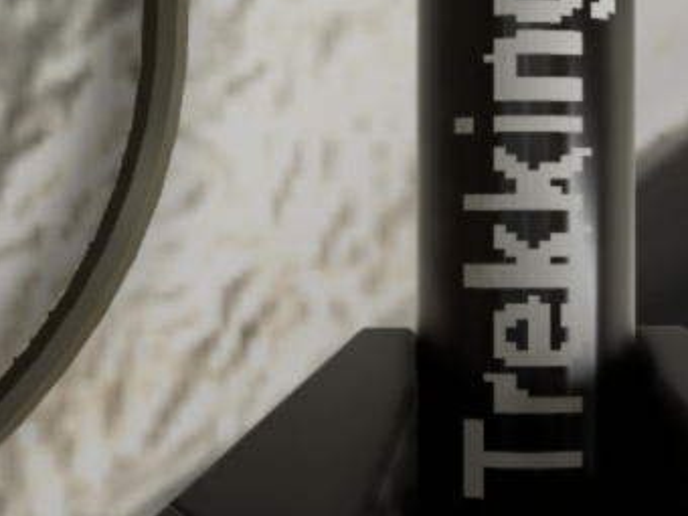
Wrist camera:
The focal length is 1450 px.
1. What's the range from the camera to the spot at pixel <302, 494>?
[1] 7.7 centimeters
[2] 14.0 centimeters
1
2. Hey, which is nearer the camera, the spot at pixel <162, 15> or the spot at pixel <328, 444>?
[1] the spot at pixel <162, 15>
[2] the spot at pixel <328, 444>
2
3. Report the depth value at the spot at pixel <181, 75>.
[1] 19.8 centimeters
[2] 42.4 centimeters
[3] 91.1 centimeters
1
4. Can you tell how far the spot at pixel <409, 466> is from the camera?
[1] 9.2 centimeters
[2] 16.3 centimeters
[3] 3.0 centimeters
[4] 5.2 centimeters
1
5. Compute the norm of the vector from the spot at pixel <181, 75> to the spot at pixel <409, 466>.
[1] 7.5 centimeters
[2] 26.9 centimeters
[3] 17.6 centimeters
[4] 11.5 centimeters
4
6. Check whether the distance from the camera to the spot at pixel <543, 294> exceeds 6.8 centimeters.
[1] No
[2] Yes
2
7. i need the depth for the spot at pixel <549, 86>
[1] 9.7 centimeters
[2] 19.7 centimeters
1
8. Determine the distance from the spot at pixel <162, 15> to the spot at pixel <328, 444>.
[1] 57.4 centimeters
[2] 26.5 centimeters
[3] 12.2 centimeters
3
